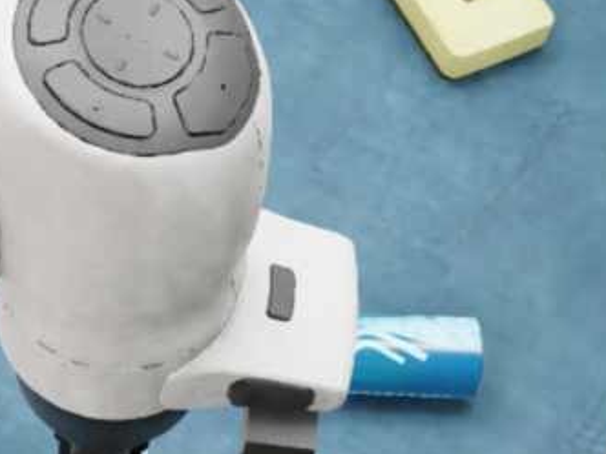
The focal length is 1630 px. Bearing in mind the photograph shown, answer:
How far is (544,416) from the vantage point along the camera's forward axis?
87.9cm

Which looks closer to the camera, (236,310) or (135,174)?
(135,174)

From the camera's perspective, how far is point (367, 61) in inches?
38.49

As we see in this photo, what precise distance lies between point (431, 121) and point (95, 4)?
0.53 m

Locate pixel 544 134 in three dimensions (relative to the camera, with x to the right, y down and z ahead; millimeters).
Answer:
(138, -54, 966)

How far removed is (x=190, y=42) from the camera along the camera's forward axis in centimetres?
45.1

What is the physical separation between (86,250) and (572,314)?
19.22 inches

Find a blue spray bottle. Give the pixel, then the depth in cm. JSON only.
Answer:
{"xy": [420, 349], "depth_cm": 84.3}

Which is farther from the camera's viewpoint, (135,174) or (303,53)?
(303,53)

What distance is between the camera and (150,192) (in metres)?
0.45

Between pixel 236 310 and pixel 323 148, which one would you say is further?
pixel 323 148

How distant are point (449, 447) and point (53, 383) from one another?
1.143ft

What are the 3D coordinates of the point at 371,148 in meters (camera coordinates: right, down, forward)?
(0.039, -0.045, 0.948)

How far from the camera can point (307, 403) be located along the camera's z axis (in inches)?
22.88

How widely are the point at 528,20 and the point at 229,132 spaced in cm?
54.5

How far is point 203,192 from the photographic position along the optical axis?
0.46m

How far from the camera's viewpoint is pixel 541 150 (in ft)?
3.15

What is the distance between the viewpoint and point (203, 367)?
0.55 m
